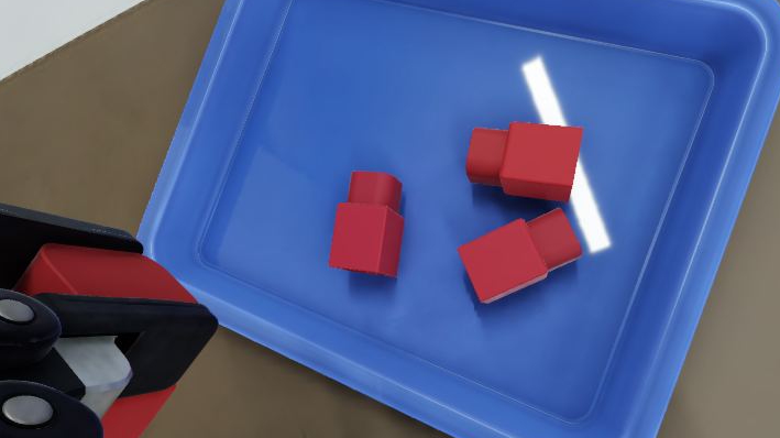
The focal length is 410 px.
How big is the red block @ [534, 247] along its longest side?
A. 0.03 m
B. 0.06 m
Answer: B.
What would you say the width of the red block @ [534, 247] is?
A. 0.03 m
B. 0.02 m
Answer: A.
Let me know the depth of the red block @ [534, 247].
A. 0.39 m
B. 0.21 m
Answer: B.
